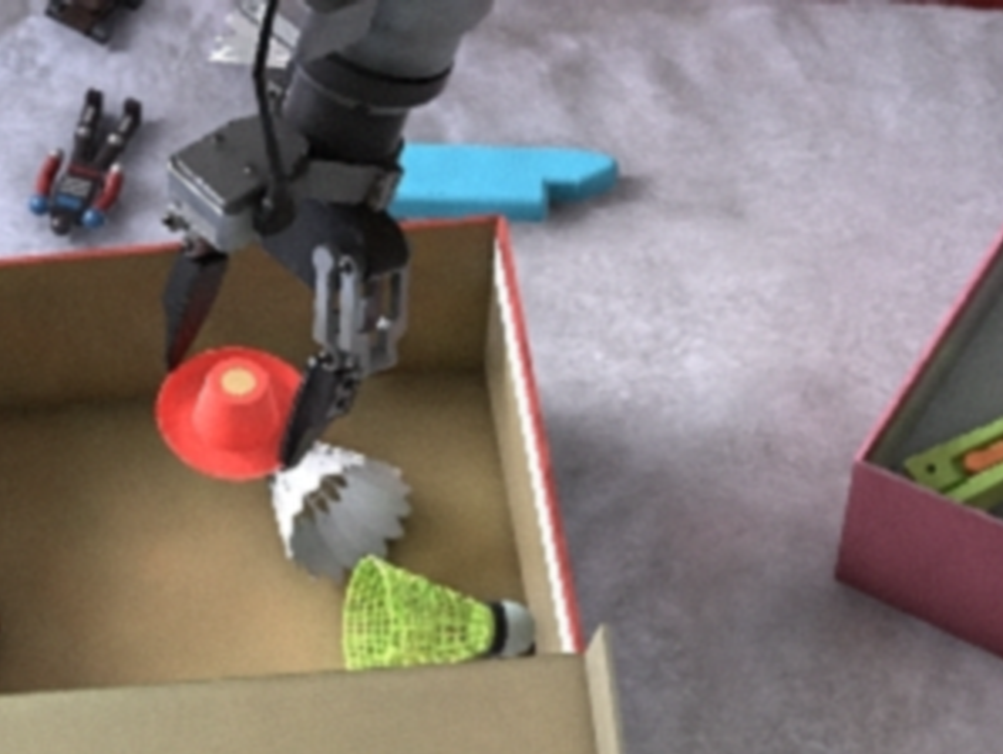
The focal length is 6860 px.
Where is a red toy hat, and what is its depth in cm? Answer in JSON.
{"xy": [247, 429], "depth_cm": 285.3}
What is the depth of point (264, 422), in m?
2.856
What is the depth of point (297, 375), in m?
2.880
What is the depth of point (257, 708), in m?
2.808
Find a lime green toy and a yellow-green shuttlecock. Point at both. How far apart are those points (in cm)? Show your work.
Lime green toy: at (987, 483), depth ≈ 295.8 cm
Yellow-green shuttlecock: at (493, 621), depth ≈ 294.2 cm
Difference in the image plane ≈ 22.1 cm
Depth difference = 295.8 − 294.2 = 1.6 cm
Straight-line distance = √(difference in the image plane² + depth difference²) = √(22.1² + 1.6²) = 22.2 cm
